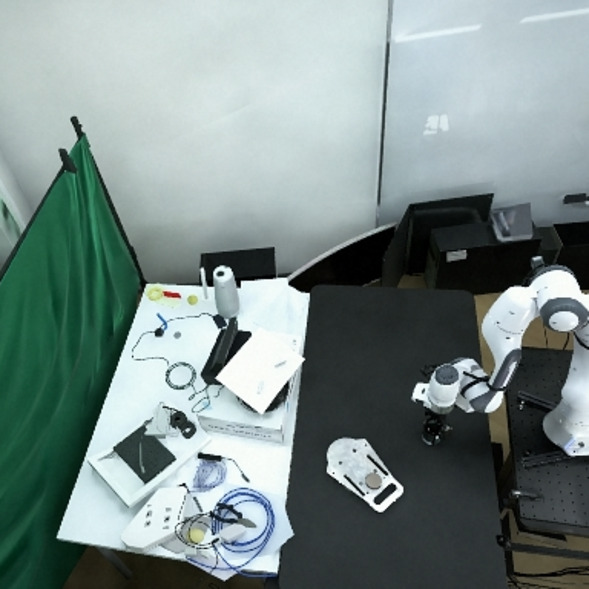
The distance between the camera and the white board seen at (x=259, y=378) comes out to 7 ft.
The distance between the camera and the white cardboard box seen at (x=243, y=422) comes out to 7 ft.
